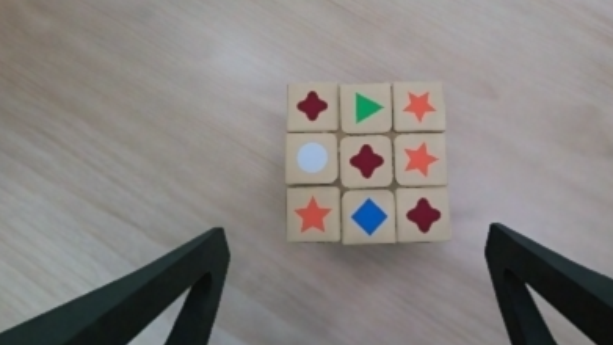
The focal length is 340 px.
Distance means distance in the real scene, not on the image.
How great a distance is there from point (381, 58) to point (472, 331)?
14.5 cm

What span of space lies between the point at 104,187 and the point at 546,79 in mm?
240

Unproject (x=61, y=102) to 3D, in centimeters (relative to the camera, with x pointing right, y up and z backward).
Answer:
(-13.0, 3.9, -20.3)

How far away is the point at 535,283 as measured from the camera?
7.9 cm

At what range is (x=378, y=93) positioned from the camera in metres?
0.12

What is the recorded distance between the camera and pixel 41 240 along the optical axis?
198mm

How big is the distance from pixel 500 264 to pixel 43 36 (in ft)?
0.84

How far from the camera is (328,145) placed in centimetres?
11.7

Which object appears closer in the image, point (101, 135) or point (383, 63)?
point (383, 63)

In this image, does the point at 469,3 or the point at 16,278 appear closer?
the point at 469,3

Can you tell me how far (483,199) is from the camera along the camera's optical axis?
0.523 feet

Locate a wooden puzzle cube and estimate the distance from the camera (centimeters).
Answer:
[358, 154], 11.5 centimeters

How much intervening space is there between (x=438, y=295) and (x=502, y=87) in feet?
0.37

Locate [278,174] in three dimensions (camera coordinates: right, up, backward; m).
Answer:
(-0.012, 0.000, -0.179)

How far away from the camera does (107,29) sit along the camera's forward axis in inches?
7.96

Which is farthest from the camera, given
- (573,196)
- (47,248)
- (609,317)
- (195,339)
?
(47,248)

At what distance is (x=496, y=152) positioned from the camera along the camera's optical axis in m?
0.16

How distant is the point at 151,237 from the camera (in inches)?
7.39
